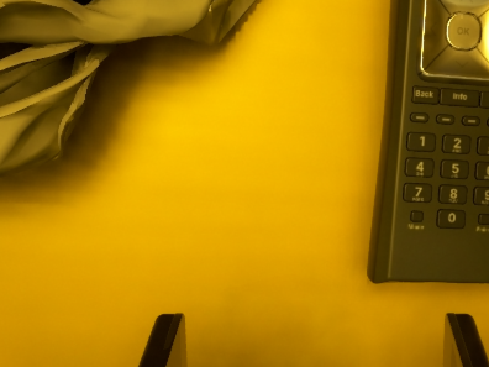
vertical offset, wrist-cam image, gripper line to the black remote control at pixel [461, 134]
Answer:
up by 2.2 centimeters
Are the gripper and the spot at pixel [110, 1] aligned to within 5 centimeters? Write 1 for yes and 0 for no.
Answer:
0
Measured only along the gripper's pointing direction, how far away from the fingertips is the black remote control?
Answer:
11.0 centimeters
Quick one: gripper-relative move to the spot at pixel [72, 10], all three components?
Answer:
left by 6.6 centimeters / up by 7.6 centimeters / forward by 4.0 centimeters
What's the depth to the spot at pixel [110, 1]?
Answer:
24.0 centimeters
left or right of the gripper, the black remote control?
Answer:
right
